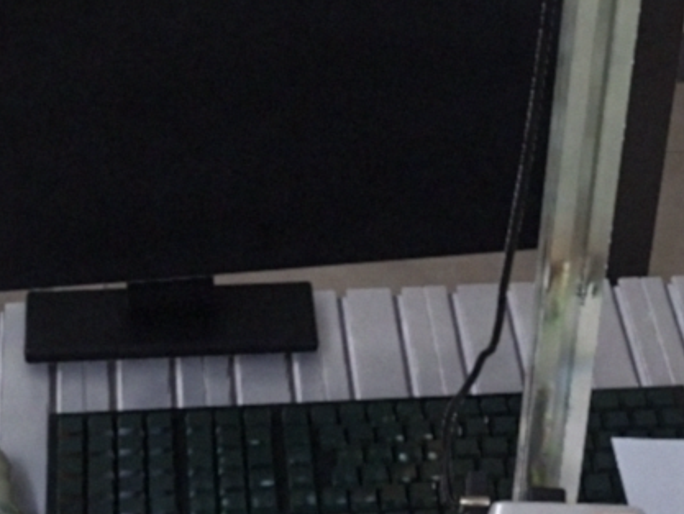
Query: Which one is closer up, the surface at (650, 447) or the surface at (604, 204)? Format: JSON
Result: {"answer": "surface at (604, 204)"}
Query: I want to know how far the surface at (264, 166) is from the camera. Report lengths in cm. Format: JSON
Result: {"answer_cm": 143}
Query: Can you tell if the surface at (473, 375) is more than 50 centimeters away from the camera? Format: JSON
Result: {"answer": true}
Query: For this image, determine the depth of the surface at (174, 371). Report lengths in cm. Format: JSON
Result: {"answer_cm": 151}
